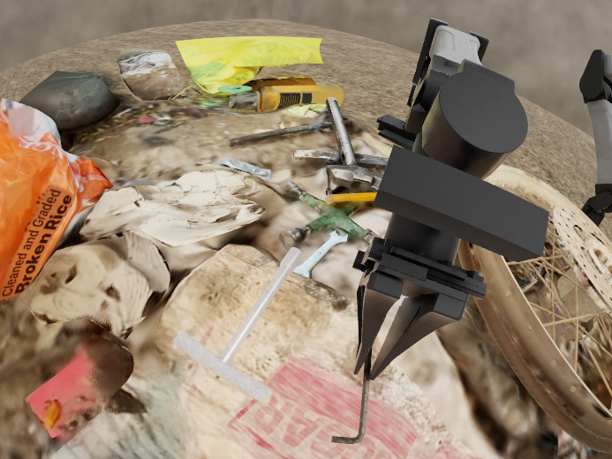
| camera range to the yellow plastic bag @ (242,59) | 91.3 centimeters |
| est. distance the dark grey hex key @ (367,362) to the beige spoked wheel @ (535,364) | 16.9 centimeters |
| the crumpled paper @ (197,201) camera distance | 44.4 centimeters |
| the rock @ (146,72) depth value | 82.7 centimeters |
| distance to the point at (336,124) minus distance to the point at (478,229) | 48.3 centimeters |
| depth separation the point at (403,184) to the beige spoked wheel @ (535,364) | 9.1 centimeters |
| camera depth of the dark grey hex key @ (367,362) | 26.2 centimeters |
